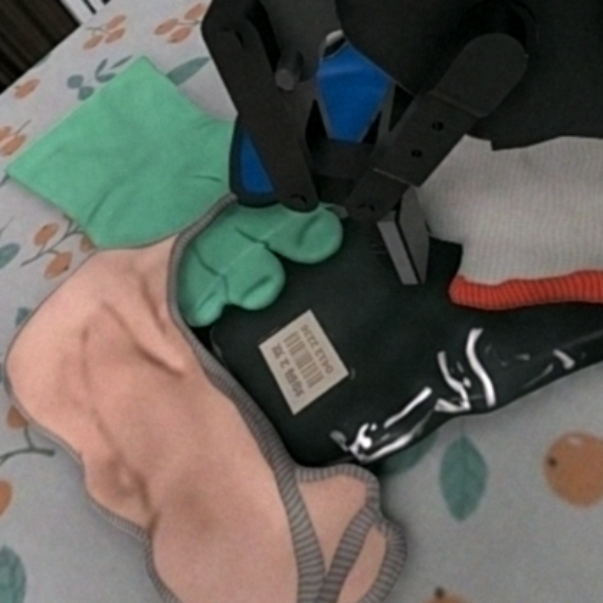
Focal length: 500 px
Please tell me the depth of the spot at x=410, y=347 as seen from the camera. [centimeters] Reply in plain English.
The spot at x=410, y=347 appears at a camera distance of 17.9cm.
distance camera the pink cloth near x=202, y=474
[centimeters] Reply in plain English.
The camera sees the pink cloth near x=202, y=474 at a depth of 19.6cm.
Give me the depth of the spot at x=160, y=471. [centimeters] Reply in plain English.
Relative to the camera, the spot at x=160, y=471 sits at a depth of 20.4cm.
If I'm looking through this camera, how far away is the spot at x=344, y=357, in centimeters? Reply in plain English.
Seen from the camera, the spot at x=344, y=357 lies at a depth of 18.9cm.
